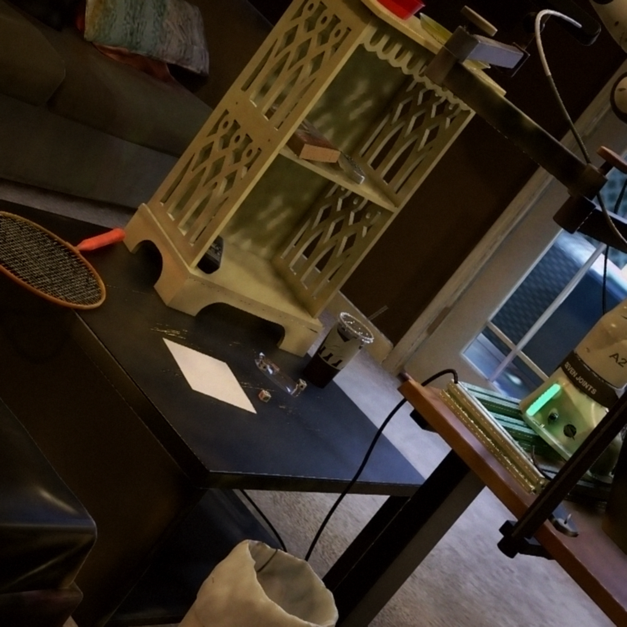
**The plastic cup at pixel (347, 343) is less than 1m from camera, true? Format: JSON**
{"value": false}

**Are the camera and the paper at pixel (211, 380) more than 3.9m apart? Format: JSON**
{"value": false}

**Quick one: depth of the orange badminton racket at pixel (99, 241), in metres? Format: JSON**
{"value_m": 3.07}

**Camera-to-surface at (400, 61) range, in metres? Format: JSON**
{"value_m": 3.04}

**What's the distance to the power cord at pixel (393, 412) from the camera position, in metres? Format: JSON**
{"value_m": 2.65}

